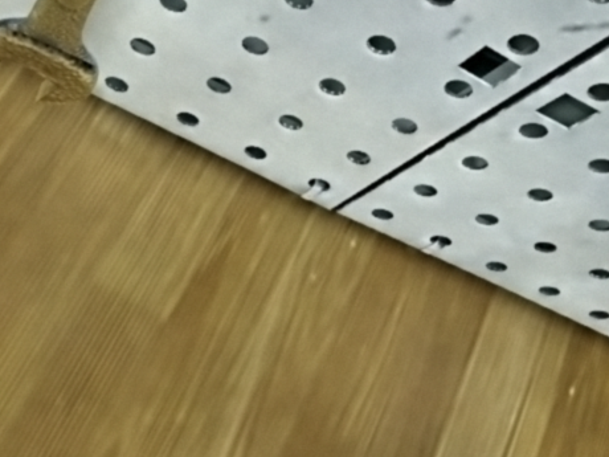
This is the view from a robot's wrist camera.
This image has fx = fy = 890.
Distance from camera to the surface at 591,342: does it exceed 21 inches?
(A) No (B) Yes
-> A
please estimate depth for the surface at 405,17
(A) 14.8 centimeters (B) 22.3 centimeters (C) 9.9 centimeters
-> B
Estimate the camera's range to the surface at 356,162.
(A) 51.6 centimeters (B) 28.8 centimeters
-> B
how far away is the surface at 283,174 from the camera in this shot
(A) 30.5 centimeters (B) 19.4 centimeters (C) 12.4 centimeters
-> A
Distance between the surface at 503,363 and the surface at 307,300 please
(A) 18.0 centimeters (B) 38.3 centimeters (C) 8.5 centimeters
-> C
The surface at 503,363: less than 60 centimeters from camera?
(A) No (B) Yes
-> B
